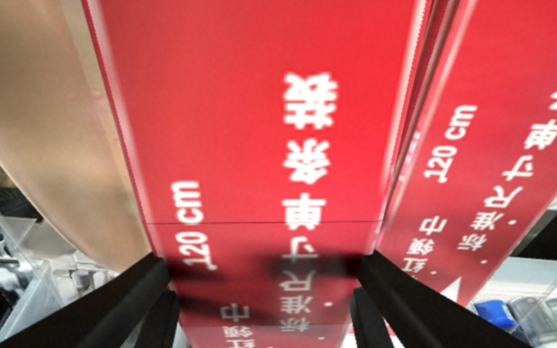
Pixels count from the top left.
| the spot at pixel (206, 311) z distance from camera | 111 millimetres. |
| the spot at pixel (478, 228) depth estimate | 139 millimetres. |
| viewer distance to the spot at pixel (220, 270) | 97 millimetres. |
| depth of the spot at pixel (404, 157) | 119 millimetres. |
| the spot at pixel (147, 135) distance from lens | 71 millimetres. |
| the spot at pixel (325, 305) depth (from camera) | 110 millimetres. |
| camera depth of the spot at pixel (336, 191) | 80 millimetres. |
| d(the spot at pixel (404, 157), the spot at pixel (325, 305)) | 57 millimetres. |
